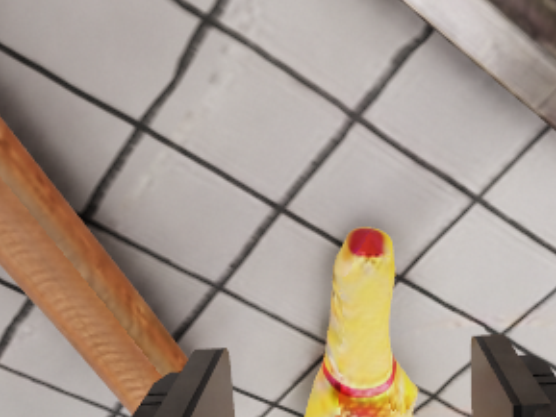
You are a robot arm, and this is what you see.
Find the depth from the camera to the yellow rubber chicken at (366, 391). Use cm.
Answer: 21.8
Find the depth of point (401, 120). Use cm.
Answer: 19.4
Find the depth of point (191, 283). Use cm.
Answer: 23.1
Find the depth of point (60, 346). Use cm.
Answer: 25.0
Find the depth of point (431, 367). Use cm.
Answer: 24.8
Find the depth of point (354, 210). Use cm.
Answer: 21.2
